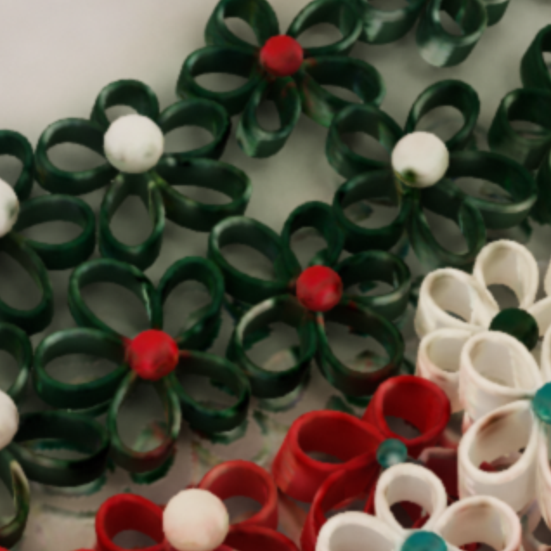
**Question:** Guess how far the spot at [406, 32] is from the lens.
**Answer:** around 59.8 centimetres

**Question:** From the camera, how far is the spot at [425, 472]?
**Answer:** around 51.3 centimetres

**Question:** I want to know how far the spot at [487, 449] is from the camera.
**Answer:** around 52.6 centimetres

